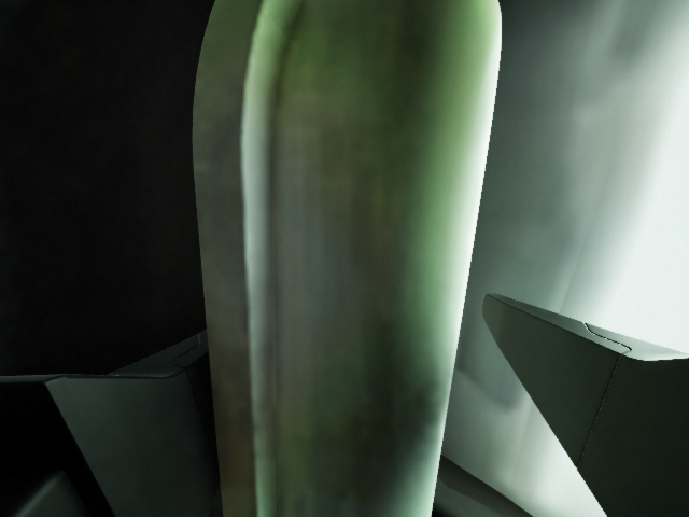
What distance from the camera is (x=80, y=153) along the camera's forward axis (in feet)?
0.221

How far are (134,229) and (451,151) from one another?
87 mm

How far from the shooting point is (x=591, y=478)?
2.40 inches

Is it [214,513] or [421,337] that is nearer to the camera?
[421,337]

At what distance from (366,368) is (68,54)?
9.8cm

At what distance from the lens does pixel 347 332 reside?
0.056 metres

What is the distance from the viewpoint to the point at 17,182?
6.1 cm

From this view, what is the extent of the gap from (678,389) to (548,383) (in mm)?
32

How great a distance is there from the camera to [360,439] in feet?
0.202

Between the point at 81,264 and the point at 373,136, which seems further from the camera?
the point at 81,264

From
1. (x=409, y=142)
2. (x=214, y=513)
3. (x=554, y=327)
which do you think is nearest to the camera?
(x=409, y=142)

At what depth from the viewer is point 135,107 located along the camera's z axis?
74mm

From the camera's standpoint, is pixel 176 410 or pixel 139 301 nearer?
pixel 176 410

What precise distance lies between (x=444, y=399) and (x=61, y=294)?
0.101m

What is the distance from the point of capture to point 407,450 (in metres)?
0.062

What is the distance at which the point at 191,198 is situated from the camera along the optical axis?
0.289 ft

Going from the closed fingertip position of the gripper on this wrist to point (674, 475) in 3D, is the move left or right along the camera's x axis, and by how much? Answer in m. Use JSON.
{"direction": "right", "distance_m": 0.047}

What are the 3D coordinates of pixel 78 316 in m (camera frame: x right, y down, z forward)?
(-0.068, 0.015, 0.072)

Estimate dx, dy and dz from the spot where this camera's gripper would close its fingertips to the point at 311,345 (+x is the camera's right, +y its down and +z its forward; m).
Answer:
(-0.024, -0.001, -0.049)

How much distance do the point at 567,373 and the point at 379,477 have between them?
0.057 metres

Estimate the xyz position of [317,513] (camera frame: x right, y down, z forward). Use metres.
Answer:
(-0.007, 0.069, 0.070)

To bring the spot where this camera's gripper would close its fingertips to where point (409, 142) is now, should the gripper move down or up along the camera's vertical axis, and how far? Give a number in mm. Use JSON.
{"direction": "up", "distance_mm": 42}

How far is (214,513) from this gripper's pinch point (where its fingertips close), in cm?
11.7

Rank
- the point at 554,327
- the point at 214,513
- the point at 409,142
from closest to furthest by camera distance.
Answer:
the point at 409,142, the point at 554,327, the point at 214,513

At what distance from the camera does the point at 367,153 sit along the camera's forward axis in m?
0.047

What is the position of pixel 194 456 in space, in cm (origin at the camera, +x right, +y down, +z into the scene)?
(-3.3, 4.5, 6.1)

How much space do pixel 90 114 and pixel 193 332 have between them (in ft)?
0.225
